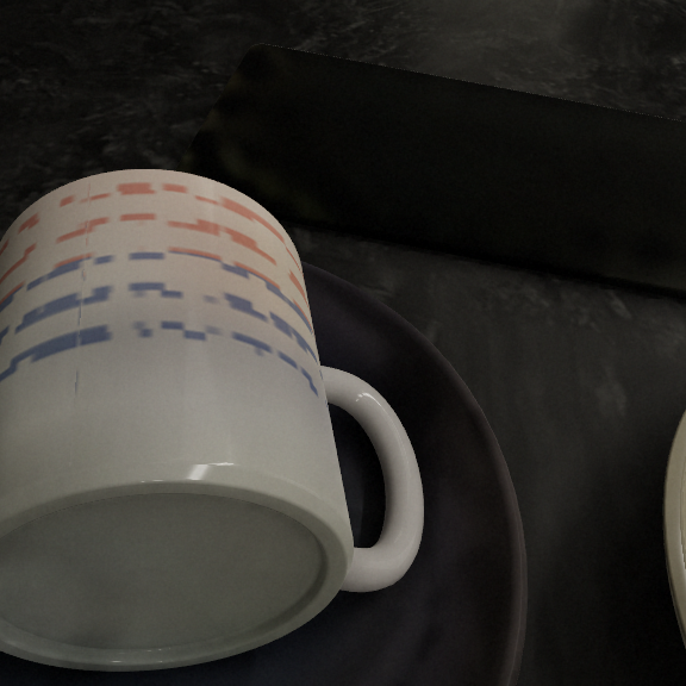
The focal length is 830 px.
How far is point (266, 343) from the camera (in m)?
0.172
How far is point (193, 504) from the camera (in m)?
0.151
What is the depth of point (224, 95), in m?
0.382
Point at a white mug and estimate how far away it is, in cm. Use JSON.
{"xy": [110, 480], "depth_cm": 13.9}
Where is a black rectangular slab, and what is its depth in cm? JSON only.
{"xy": [298, 113], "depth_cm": 37.7}
